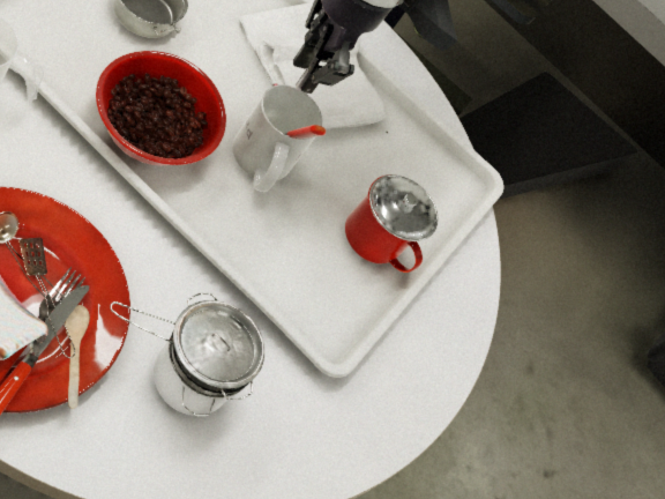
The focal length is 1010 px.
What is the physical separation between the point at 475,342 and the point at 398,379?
136 mm

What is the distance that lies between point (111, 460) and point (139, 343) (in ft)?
0.441

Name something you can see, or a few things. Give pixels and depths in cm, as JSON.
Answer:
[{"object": "white mug", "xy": [264, 153], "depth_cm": 123.2}]

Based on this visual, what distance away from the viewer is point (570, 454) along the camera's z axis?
2.281m

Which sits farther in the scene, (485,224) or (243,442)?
(485,224)

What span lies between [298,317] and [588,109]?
1.782 m

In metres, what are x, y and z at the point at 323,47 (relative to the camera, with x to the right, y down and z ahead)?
(-0.010, -0.228, 1.143)

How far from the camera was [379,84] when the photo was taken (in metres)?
1.454

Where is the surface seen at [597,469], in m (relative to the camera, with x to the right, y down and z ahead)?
(0.570, 0.474, 2.295)

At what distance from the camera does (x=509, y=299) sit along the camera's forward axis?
7.951ft

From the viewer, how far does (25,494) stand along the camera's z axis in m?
1.693

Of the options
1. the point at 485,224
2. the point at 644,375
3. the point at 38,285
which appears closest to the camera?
the point at 38,285

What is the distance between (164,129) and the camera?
121.3 cm

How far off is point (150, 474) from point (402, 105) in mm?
666

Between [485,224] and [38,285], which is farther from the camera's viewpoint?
[485,224]

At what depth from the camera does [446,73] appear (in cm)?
272.3

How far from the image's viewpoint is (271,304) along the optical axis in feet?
3.833

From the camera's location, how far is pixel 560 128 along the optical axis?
2.675 m
